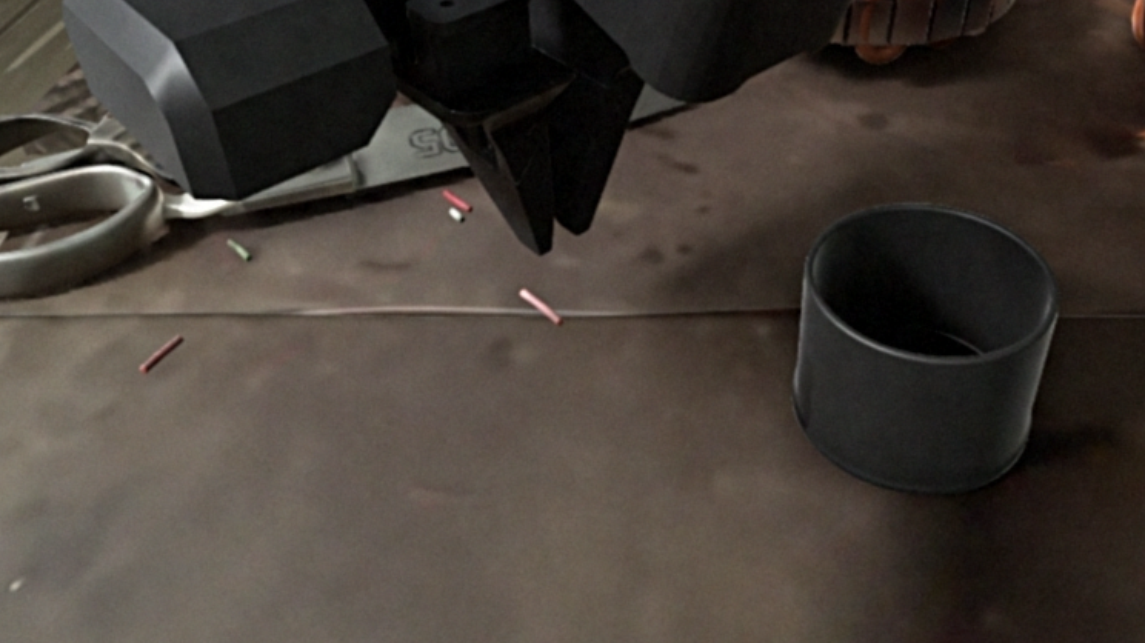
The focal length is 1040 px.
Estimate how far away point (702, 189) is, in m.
0.356
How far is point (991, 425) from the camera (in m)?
0.237
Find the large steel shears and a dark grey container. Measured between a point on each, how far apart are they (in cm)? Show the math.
Large steel shears: pixel (20, 276), depth ~ 31.9 cm
Dark grey container: pixel (956, 402), depth ~ 22.9 cm
Gap in the image plane ~ 26.1 cm
Depth gap = 31.9 - 22.9 = 9.0 cm
Straight-line distance = sqrt(gap in the image plane**2 + depth gap**2) = sqrt(26.1**2 + 9.0**2) = 27.6 cm
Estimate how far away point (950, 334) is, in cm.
28.6
